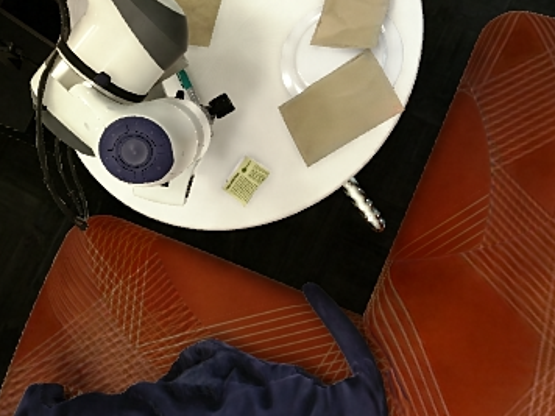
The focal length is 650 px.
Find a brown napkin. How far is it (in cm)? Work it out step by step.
Position in the image: (314, 133)
Endpoints: (290, 135), (387, 77)
Span in pixels = √((387 - 290)² + (135 - 77)²) = 113 px
True span ≈ 16.6 cm
Depth = focal length · true span / span in pixels = 650 · 16.6 / 113 = 95.5 cm
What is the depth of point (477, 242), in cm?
115.7
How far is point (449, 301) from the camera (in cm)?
114.6
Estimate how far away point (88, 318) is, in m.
1.281
